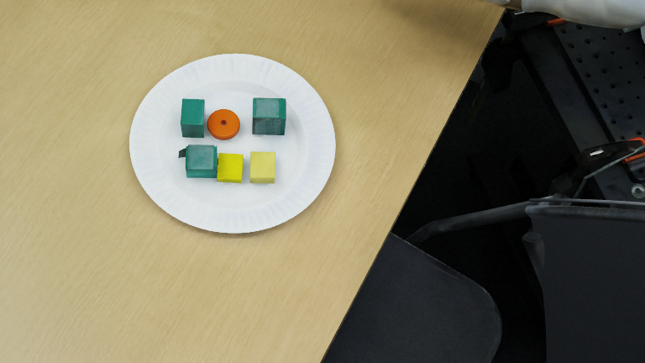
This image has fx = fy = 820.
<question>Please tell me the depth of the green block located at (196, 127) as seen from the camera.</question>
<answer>Approximately 35.6in.</answer>
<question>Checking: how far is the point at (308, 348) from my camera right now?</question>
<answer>About 33.0in from the camera.</answer>
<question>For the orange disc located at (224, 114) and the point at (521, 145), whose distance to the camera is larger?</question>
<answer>The point at (521, 145) is the more distant one.</answer>
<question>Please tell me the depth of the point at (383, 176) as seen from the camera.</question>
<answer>It's about 36.7in away.</answer>
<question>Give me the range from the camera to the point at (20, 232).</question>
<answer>Roughly 34.0in from the viewpoint.</answer>
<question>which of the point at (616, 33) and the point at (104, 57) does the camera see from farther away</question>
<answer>The more distant is the point at (616, 33).</answer>
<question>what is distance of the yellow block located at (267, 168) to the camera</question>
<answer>The depth is 35.5in.</answer>
